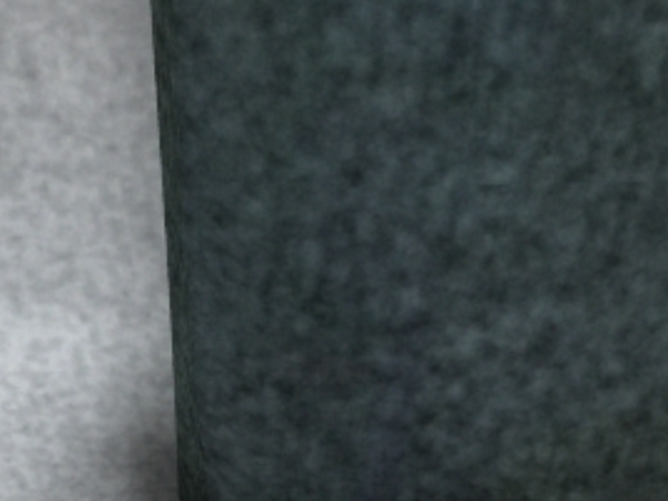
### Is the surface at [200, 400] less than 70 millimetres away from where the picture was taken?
no

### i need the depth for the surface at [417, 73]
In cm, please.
8.4 centimetres

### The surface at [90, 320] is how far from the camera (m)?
0.117 metres

